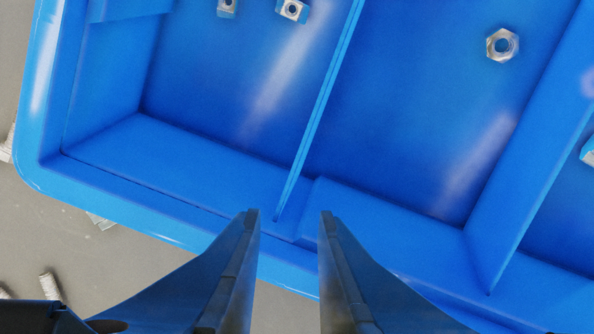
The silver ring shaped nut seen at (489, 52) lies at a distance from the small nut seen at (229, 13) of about 4 inches.
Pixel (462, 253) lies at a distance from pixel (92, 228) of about 7 inches.
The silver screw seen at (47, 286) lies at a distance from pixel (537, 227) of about 10 inches.
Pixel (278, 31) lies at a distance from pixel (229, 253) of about 6 inches.
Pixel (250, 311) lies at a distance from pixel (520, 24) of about 7 inches.
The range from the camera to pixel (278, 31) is 10 inches.
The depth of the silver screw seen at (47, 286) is 12 inches.
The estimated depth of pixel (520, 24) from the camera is 9 inches.
